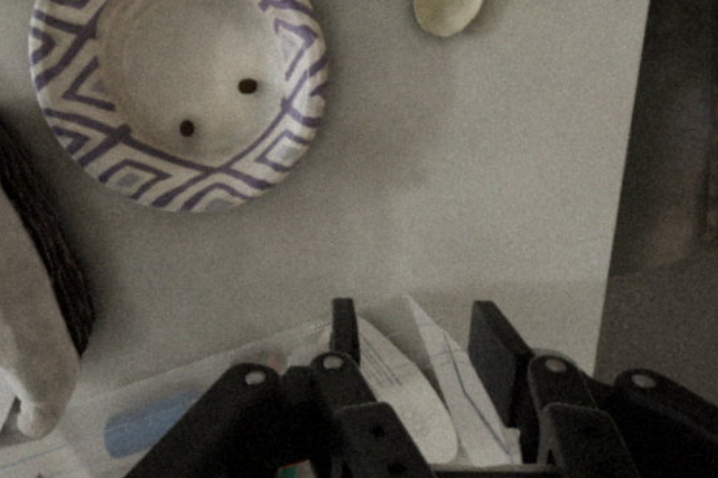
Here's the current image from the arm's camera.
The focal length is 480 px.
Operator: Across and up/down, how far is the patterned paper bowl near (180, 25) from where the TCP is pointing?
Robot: left: 0.110 m / up: 0.114 m
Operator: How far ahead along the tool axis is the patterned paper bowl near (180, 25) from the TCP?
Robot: 0.136 m
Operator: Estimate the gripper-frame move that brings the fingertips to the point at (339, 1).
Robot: left: 0.020 m / up: 0.127 m / forward: 0.137 m
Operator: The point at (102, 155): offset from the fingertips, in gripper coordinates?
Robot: left: 0.150 m / up: 0.044 m / forward: 0.111 m
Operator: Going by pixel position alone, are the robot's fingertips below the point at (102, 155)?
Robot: yes
